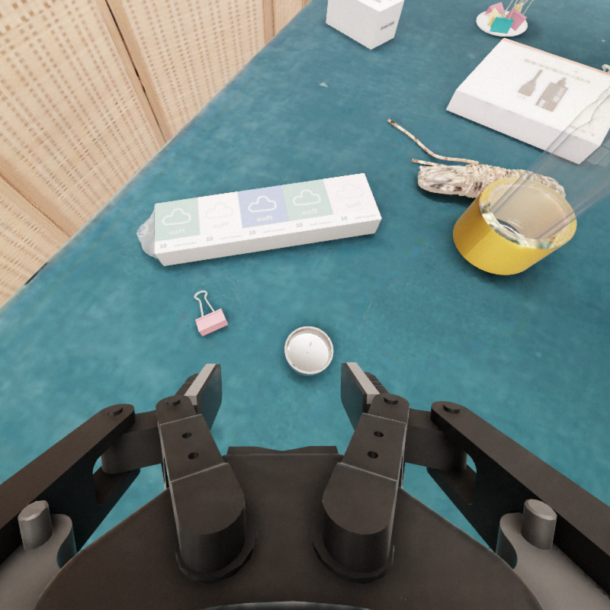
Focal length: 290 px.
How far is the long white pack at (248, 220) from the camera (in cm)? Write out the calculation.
Physical size: about 30.3 cm
Opposite edges: (138, 238), (375, 201)
Size in pixels = sqrt((375 - 138)^2 + (238 - 201)^2) = 240 px
Distance from the camera = focal length * physical size / size in pixels = 290 * 30.3 / 240 = 36.6 cm
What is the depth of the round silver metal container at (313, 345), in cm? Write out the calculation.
Physical size: about 5.2 cm
Opposite edges: (308, 326), (308, 375)
Size in pixels = 375 - 326 = 49 px
Distance from the camera = focal length * physical size / size in pixels = 290 * 5.2 / 49 = 30.8 cm
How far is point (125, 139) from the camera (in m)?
0.904
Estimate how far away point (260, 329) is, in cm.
33.2
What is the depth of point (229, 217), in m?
0.359
